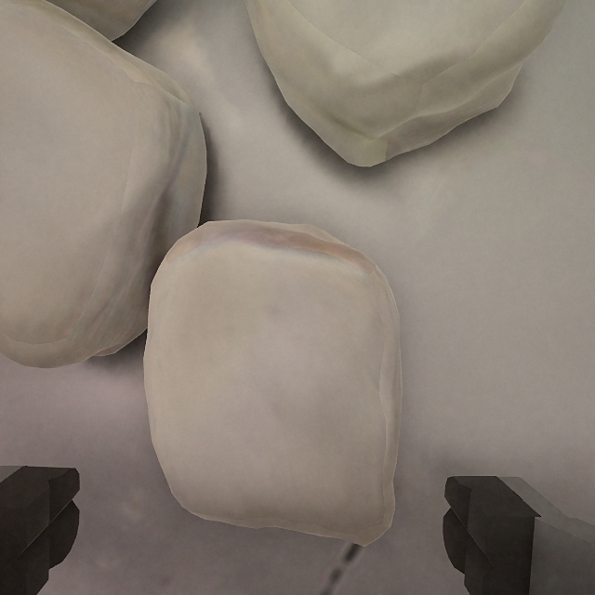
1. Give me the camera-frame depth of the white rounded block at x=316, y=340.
4.0 inches.
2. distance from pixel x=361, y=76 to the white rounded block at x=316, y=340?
2.5 inches.
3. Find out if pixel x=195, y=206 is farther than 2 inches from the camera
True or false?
True.
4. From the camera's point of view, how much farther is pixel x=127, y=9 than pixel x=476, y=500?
1.9 inches.
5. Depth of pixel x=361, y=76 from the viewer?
3.6 inches.
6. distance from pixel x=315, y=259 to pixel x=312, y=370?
1.1 inches.
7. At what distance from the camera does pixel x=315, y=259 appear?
3.8 inches.
